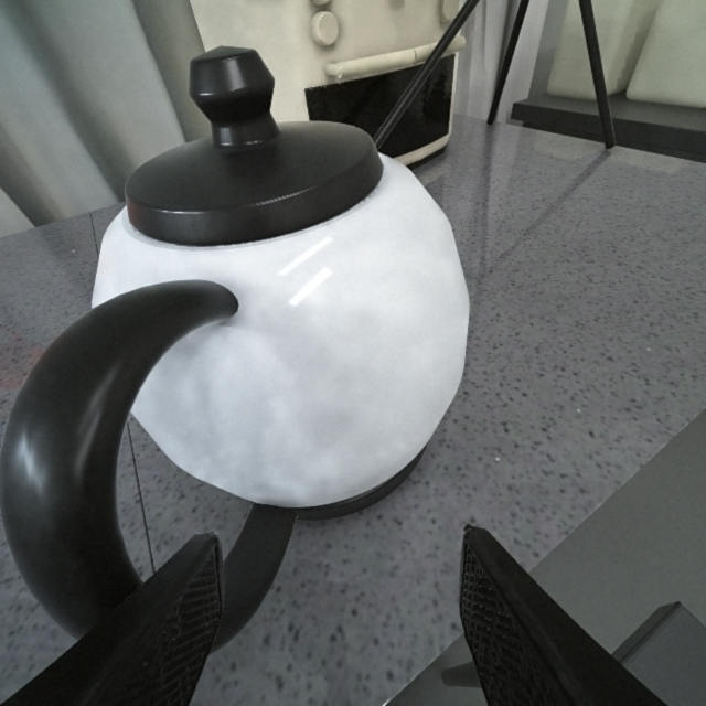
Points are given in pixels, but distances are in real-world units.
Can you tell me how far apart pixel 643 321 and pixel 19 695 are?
360 millimetres

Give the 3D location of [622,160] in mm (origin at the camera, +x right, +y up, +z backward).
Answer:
(378, 270, -484)

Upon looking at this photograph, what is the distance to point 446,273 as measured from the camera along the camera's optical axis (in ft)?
0.40

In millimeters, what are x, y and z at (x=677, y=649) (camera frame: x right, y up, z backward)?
(183, -167, -194)

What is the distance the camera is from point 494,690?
0.212 ft

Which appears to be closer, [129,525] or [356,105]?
[129,525]

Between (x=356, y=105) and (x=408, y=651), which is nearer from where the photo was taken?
(x=408, y=651)

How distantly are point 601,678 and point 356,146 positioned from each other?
13.8 cm

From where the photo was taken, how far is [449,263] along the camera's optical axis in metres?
0.12

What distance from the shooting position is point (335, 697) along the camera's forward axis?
0.472ft

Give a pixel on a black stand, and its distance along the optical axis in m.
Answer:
(409,95), 0.402 m

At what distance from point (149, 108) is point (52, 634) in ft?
2.15

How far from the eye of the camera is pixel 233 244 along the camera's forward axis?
10.0cm

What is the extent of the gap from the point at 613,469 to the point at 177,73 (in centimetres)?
72.5

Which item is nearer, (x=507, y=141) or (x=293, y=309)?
(x=293, y=309)

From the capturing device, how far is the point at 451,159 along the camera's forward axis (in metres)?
0.55

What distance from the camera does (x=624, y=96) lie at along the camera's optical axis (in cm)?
80.0

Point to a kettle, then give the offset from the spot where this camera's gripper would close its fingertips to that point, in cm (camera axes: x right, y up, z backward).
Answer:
(231, 337), offset (-3.2, 5.4, -1.4)

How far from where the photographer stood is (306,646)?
156 mm
